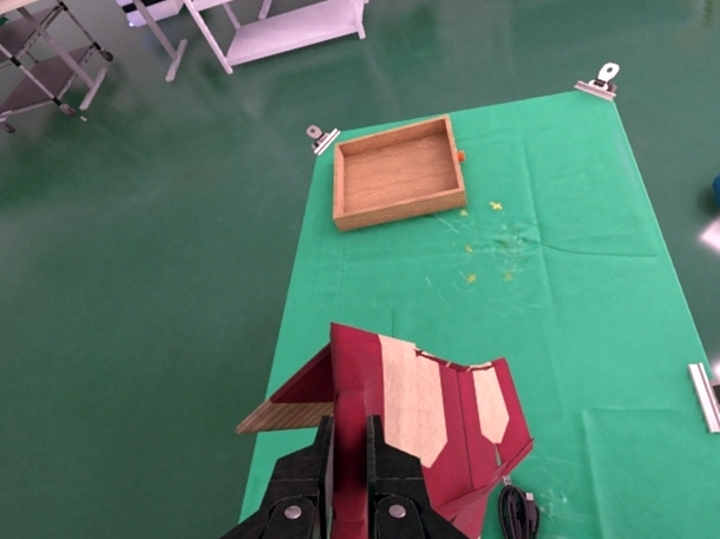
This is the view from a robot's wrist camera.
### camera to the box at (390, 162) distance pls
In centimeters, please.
It's 83 cm away.

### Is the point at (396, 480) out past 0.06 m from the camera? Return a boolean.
true

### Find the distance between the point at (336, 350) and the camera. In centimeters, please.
Approximately 17 cm.

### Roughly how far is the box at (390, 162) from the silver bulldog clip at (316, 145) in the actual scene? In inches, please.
Best guess: 8 in.

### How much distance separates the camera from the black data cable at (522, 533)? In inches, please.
18 in, roughly.

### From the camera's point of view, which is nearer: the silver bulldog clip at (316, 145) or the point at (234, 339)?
That's the silver bulldog clip at (316, 145).

